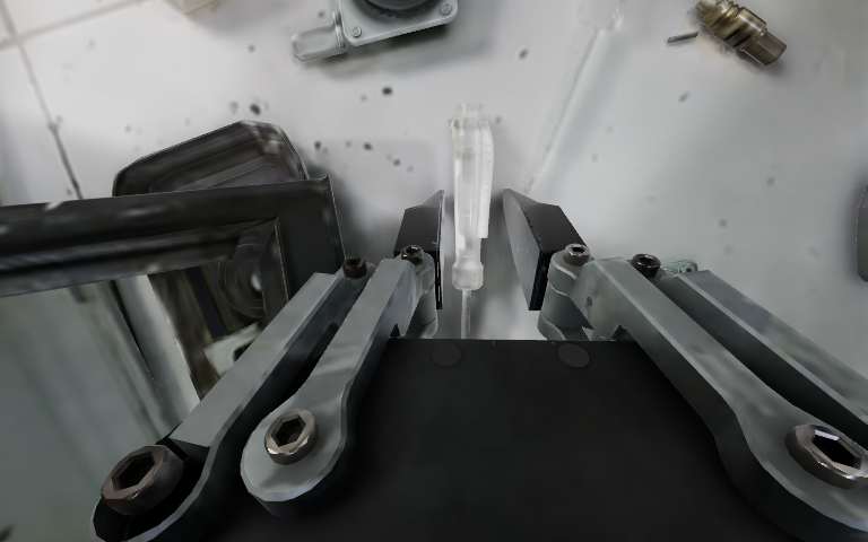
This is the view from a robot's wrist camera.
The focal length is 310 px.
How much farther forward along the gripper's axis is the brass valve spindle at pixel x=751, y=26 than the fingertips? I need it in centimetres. 1.8 centimetres.
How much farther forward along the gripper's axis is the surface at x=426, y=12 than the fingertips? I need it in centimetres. 1.8 centimetres.
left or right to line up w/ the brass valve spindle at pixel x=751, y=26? Right.
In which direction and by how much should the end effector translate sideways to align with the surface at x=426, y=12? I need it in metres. Left by 0.020 metres.
